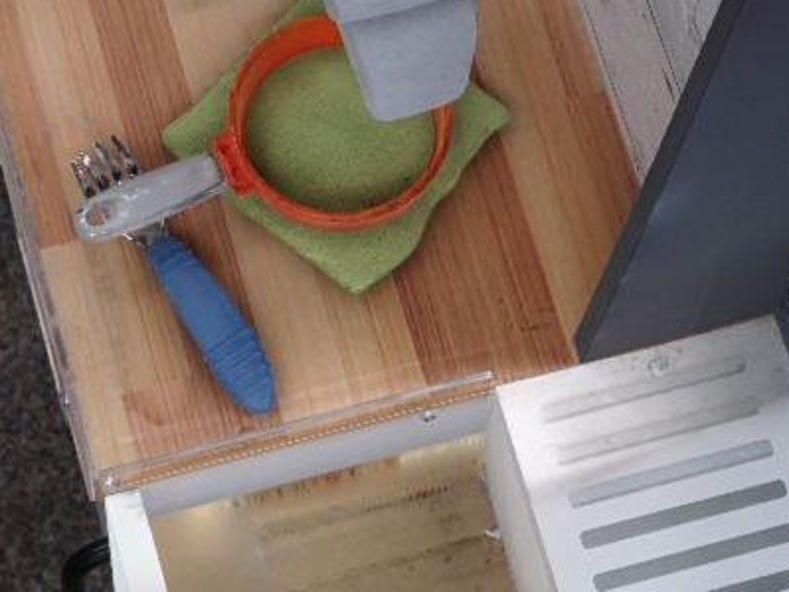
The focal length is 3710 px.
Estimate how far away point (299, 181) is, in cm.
150.5
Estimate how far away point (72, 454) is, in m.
2.03
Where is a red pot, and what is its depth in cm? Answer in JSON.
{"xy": [228, 159], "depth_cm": 148.4}
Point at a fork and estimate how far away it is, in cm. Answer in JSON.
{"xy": [226, 347], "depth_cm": 147.7}
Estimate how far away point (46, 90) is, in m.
1.53
